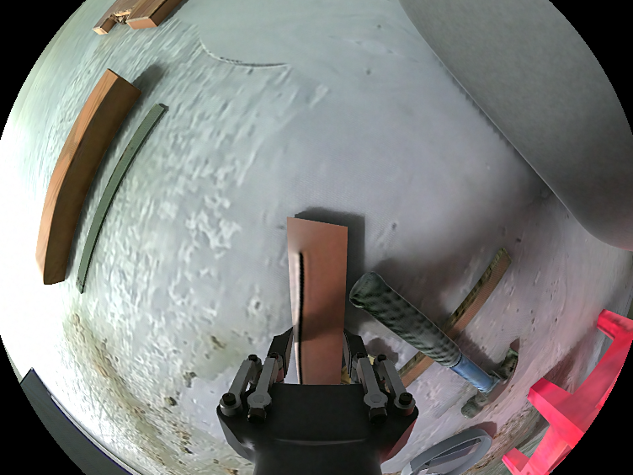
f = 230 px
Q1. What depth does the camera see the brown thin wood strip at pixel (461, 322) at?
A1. 0.191 m

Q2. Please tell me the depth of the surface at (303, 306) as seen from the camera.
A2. 0.175 m

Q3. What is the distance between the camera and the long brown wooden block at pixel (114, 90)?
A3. 0.141 m

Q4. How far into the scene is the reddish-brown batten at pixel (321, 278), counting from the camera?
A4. 0.173 m

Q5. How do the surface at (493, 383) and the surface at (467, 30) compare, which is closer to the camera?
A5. the surface at (467, 30)

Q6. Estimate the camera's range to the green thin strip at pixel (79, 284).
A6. 0.194 m

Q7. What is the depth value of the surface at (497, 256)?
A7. 0.188 m

